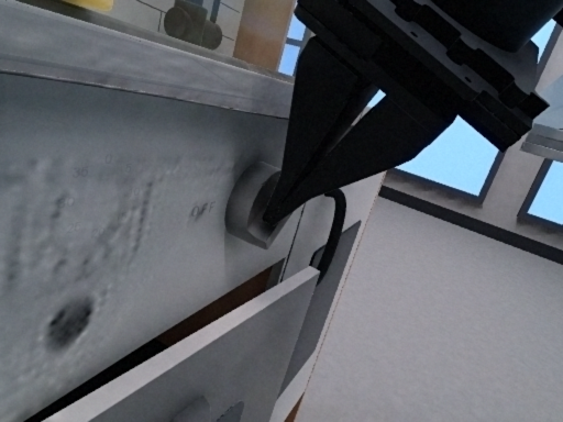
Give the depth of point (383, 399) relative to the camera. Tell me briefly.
The photo places point (383, 399) at a depth of 101.2 centimetres.
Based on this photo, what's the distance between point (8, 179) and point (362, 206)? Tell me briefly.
Between point (8, 179) and point (362, 206), the distance is 40.7 centimetres.
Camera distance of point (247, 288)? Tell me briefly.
The camera is separated from point (247, 288) by 30.4 centimetres.
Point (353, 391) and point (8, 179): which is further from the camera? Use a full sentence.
Given point (353, 391) and point (8, 179), the farther one from the lens is point (353, 391).
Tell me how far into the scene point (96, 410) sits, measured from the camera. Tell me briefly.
In camera coordinates, point (96, 410) has a depth of 12.6 centimetres.
